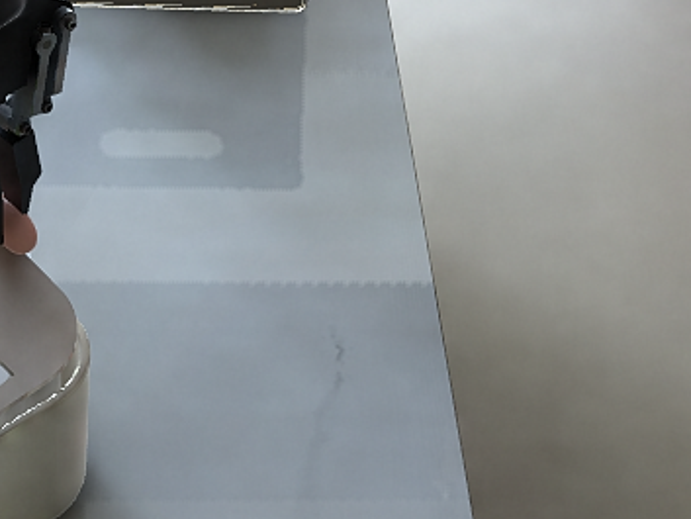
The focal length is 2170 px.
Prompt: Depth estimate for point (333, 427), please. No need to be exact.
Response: 115 cm

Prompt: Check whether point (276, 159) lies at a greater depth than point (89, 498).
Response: Yep

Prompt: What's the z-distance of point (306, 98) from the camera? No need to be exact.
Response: 133 cm

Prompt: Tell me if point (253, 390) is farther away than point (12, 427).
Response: Yep

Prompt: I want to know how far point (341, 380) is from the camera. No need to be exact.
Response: 117 cm

